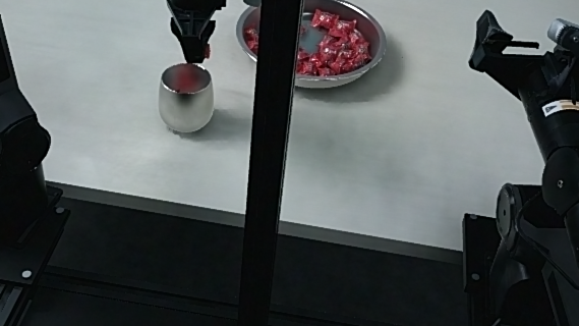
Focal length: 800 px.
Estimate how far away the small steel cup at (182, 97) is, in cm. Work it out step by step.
Physical size ≈ 7.1 cm
Edge pixels: (158, 97), (213, 97)
Apparent size = 213 - 158 = 55 px
Distance = focal length × physical size / apparent size = 800 × 7.1 / 55 = 103.3 cm
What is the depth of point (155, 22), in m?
1.274
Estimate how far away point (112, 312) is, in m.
0.876
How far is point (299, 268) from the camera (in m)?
1.863
